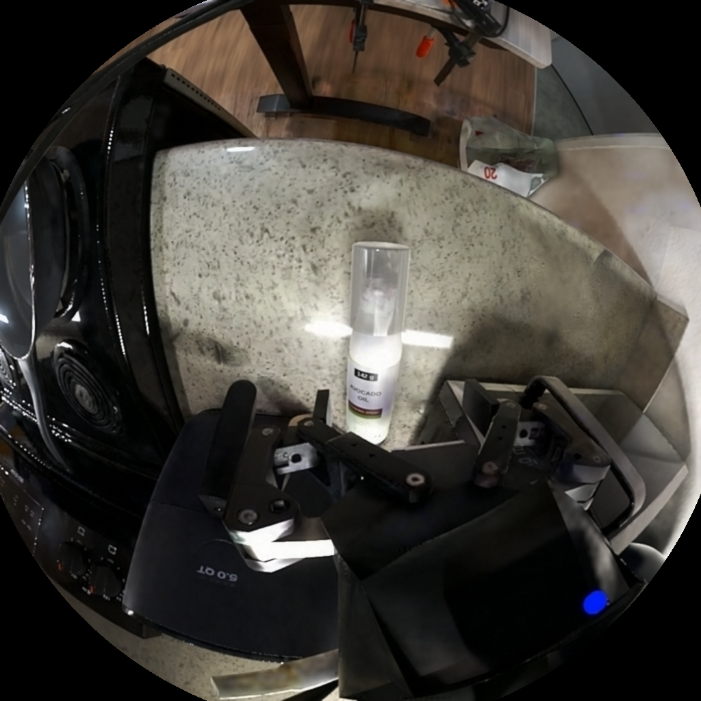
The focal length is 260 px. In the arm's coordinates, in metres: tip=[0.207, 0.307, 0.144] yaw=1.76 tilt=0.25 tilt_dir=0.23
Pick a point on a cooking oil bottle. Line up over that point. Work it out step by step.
Cooking oil bottle: at (370, 312)
Going straight down, the gripper lands at: (381, 343)
Offset right in the picture ≈ -0.010 m
Offset up in the picture ≈ 0.029 m
Picture right, in the arm's axes = (cos(yaw), sin(yaw)) = (cos(1.76), sin(1.76)) = (-0.188, 0.982)
Picture up, in the arm's axes = (-sin(yaw), cos(yaw)) = (-0.982, -0.188)
Move = offset right * picture right + offset up * picture up = -0.010 * (-0.188, 0.982) + 0.029 * (-0.982, -0.188) = (-0.027, -0.015) m
Goal = tip + move = (0.207, 0.307) + (-0.027, -0.015) = (0.180, 0.292) m
Length of the move = sqrt((-0.027)^2 + (-0.015)^2) = 0.031 m
Lined up before moving (within 0.02 m)? 0.031 >= 0.02, so no
